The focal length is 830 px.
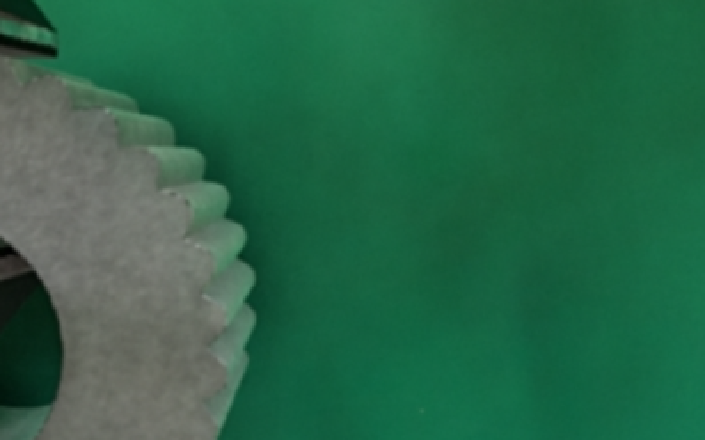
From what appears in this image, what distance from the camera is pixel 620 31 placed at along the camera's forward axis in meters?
0.20

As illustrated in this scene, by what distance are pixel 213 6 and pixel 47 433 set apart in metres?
0.11

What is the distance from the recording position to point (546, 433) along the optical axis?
0.21 metres

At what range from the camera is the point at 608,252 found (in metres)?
0.21

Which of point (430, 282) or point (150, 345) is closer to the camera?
point (150, 345)

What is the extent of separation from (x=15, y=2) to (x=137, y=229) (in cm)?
4.5

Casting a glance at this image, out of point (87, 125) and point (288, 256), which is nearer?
point (87, 125)

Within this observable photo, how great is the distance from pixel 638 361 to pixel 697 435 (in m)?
0.03

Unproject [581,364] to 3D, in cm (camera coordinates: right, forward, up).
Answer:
(5.9, 21.1, -3.7)

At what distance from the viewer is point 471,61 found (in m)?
0.20

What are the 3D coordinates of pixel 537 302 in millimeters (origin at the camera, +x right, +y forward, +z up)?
(47, 209, -21)

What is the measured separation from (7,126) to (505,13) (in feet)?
0.39

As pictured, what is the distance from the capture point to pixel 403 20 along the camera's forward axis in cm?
20.2

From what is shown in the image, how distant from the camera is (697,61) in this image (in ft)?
0.67

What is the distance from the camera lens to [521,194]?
20.7 centimetres

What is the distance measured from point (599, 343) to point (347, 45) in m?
0.10

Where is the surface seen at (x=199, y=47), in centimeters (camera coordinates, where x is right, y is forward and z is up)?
(-3.7, 20.2, 4.2)

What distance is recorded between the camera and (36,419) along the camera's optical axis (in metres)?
0.19

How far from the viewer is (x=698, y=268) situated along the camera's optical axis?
21.0 cm

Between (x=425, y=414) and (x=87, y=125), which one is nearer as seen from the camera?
(x=87, y=125)

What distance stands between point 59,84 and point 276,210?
0.240ft
